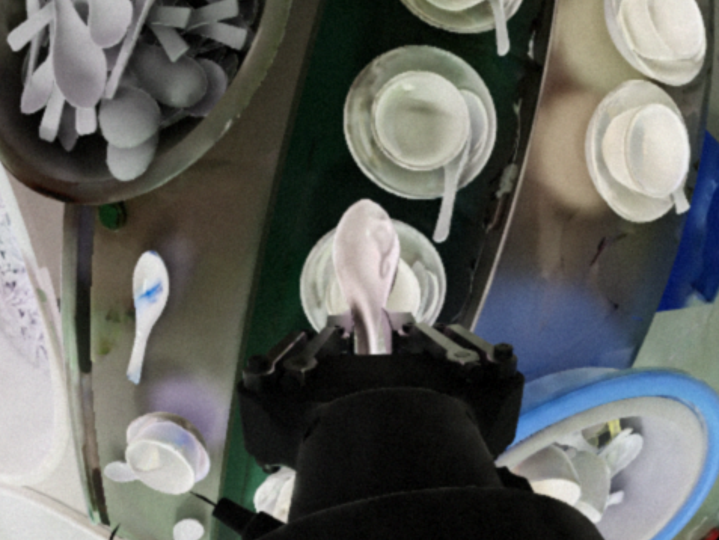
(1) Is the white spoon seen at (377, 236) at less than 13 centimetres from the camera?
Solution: No.
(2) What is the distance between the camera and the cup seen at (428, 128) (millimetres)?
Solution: 314 millimetres.
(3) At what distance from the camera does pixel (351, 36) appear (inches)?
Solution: 11.9 inches.
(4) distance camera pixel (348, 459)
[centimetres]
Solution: 7.1 centimetres.
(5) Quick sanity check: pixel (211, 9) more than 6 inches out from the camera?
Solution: Yes.
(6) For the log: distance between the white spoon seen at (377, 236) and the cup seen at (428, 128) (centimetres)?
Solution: 14.1 centimetres.
